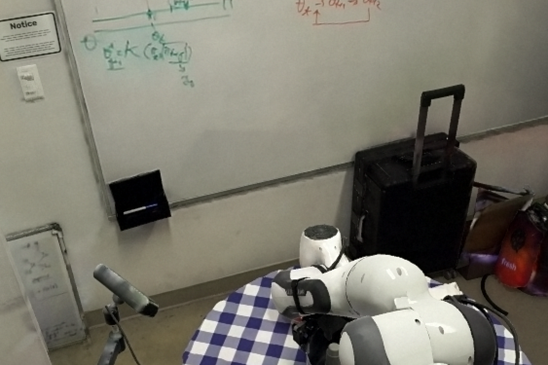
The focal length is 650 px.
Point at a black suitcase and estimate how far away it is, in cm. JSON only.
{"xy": [421, 204], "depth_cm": 264.6}
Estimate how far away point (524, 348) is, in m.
2.632
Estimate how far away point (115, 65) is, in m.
2.268
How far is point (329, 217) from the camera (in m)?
2.963
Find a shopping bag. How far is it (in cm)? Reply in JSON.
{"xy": [530, 258], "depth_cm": 269.2}
